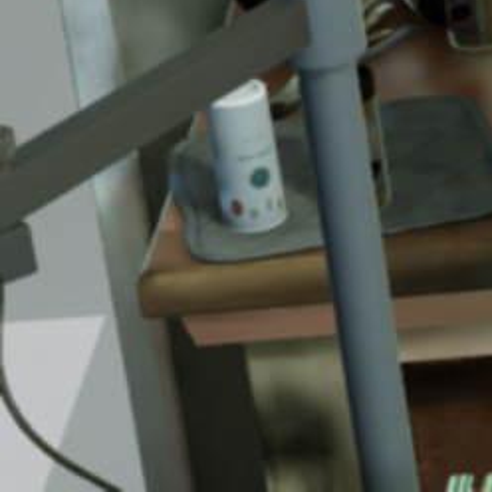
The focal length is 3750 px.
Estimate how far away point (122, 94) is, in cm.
176.2
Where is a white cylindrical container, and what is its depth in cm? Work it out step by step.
Position in the image: (252, 137)
Endpoints: (214, 162), (275, 152)
Size in pixels = sqrt((275 - 214)^2 + (162 - 152)^2) = 62 px
True size ≈ 4.0 cm
Distance from the camera = focal length * true size / size in pixels = 3750 * 4.0 / 62 = 241.9 cm
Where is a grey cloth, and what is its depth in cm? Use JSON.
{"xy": [427, 163], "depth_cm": 248.7}
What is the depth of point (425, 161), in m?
2.49
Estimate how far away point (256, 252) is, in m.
2.39
